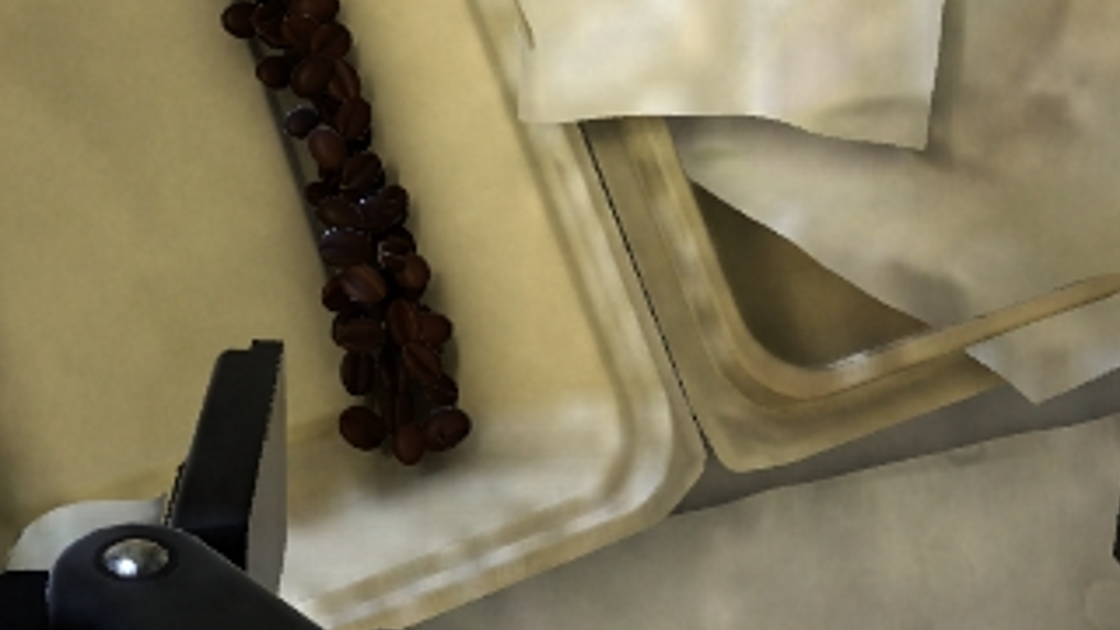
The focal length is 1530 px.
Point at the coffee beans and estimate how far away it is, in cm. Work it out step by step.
Location: (327, 89)
Edge pixels: (294, 49), (335, 127)
Span in pixels = √((335 - 294)² + (127 - 49)²) = 88 px
Real span ≈ 2.0 cm
Depth = focal length × real span / span in pixels = 1530 × 2.0 / 88 = 34.8 cm
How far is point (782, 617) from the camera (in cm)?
31.7
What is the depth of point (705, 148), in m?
0.31
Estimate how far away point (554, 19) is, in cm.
31.2
